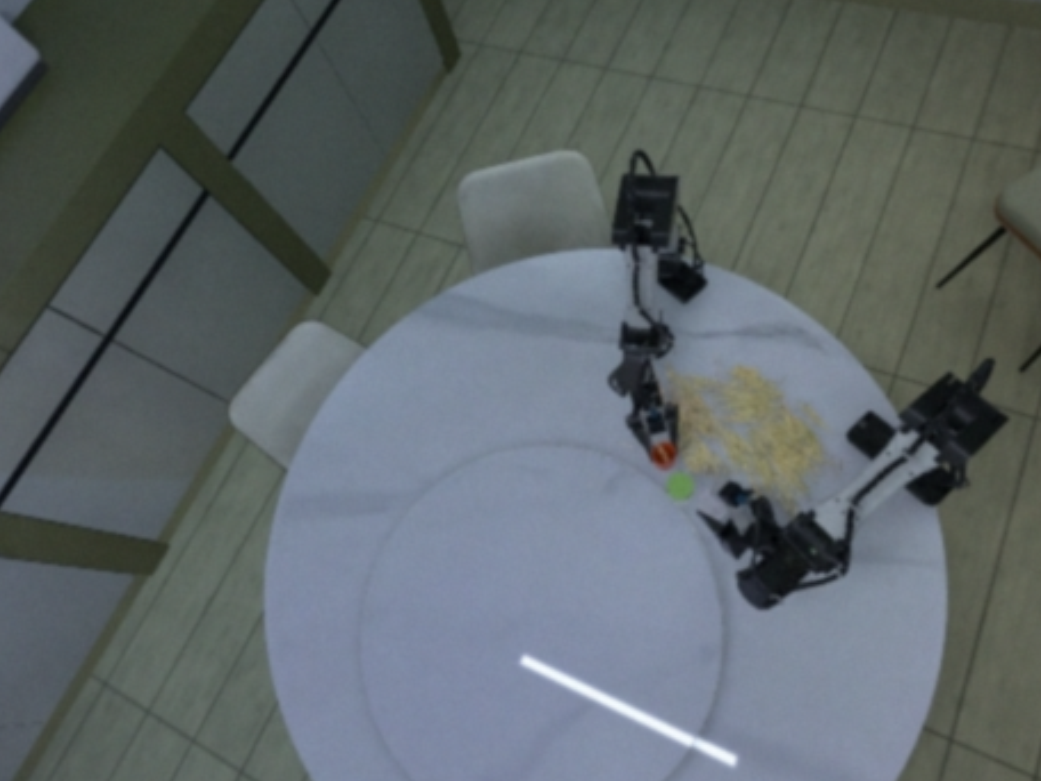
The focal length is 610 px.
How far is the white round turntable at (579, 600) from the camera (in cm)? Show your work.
Actual size: about 69.4 cm
Edges: (407, 773), (675, 505)
Apparent size = sqrt((675 - 407)^2 + (773 - 505)^2) = 379 px
Depth = focal length * actual size / apparent size = 610 * 69.4 / 379 = 111.7 cm
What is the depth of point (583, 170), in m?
1.420
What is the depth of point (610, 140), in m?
2.474
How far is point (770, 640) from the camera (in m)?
1.105
